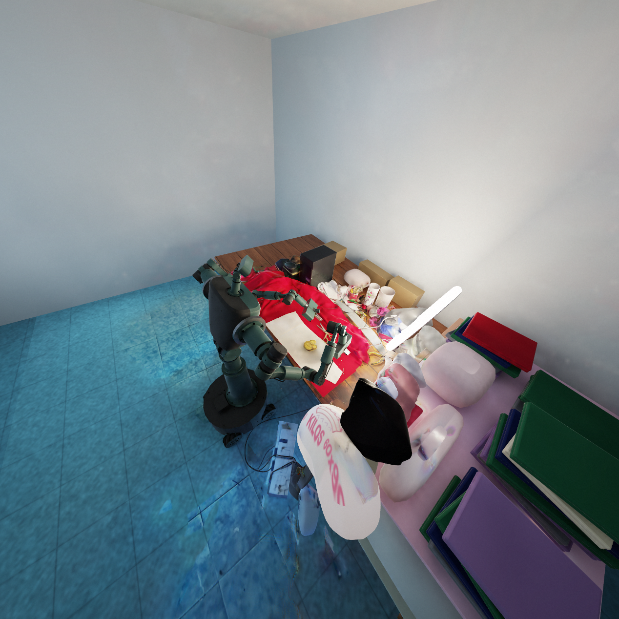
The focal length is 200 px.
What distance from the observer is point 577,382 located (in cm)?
118.4

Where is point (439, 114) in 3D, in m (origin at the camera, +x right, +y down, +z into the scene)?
(0.786, -1.179, 1.259)

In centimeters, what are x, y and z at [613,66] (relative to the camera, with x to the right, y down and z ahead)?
(116.4, -93.0, 80.0)

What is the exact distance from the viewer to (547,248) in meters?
1.095

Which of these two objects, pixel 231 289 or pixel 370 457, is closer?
pixel 370 457

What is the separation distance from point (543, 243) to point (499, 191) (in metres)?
0.368

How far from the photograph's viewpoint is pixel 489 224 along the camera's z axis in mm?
1250

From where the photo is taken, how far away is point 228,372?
1.321 m

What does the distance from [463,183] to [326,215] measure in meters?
1.348

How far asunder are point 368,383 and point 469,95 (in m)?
1.625

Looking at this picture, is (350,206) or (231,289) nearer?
(231,289)

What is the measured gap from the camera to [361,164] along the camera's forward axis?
5.861 feet

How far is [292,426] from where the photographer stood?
1504mm

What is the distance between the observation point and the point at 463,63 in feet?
3.629

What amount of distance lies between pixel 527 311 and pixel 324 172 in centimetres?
206.7

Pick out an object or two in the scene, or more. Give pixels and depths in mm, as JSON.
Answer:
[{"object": "black box", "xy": [309, 269], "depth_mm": 1648}, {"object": "big white bag", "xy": [355, 502], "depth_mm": 606}]

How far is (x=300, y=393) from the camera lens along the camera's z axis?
6.449 feet

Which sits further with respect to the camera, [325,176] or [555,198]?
[325,176]
